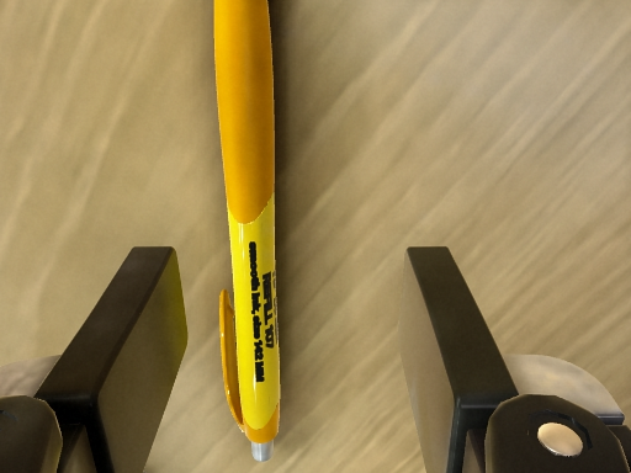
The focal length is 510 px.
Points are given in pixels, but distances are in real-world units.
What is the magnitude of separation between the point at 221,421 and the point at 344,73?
0.343 feet

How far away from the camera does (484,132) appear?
0.110 m

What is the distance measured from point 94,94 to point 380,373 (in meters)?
0.100

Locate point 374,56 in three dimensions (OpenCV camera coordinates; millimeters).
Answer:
(12, -36, 103)

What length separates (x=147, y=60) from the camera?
10.3 centimetres

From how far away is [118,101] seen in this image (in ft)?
0.350

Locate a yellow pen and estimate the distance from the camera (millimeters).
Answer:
(243, 179), 103 millimeters

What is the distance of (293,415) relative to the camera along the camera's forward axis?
14.9 centimetres

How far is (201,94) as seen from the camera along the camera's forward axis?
0.348 ft

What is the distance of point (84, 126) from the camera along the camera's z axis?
0.109 metres

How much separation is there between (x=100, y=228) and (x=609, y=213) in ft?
0.392

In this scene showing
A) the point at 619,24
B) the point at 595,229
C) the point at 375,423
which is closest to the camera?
the point at 619,24

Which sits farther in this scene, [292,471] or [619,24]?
[292,471]

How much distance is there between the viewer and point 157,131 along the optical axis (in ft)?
0.360

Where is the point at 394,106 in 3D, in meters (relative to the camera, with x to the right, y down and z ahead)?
(0.017, -0.027, 0.108)

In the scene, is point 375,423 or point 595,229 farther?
point 375,423

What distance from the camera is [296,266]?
126 mm

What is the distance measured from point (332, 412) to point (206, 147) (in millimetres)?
85
